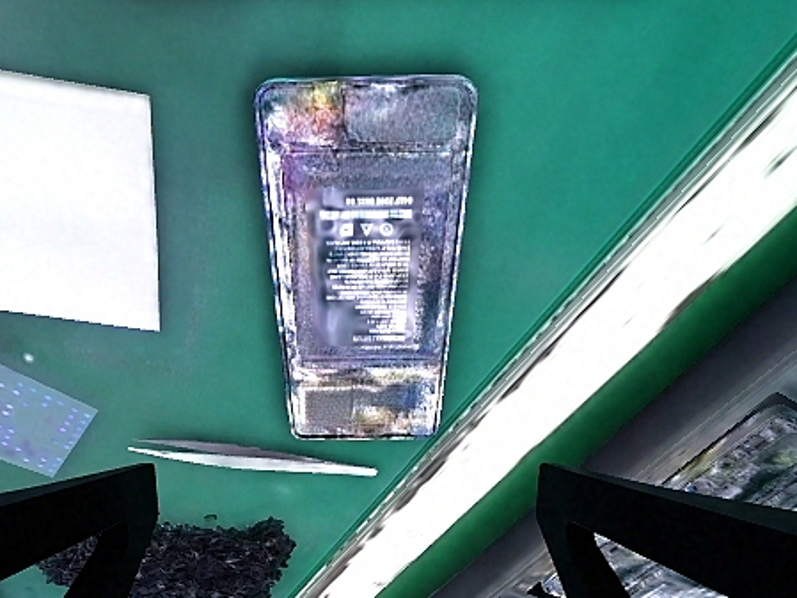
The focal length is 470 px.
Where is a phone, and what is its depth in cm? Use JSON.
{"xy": [394, 153], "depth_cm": 16.3}
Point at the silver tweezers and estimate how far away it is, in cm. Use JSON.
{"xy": [281, 462], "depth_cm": 24.7}
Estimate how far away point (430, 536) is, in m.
0.291
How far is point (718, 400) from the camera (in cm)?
21.8
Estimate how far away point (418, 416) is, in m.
0.230
